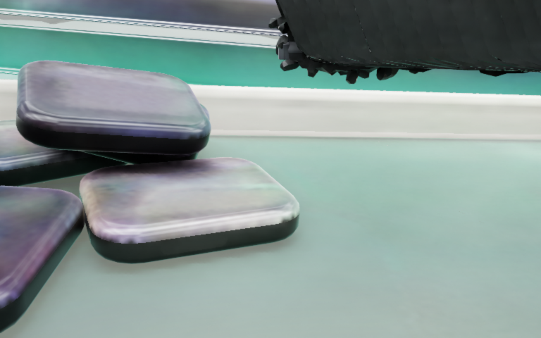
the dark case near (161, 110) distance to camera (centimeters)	13
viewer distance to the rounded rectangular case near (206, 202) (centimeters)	11
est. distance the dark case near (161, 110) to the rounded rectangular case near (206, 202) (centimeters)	3
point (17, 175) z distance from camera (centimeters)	13
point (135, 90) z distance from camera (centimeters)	14
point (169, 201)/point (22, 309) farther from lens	point (169, 201)
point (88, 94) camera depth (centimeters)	13
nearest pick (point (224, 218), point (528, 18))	point (528, 18)
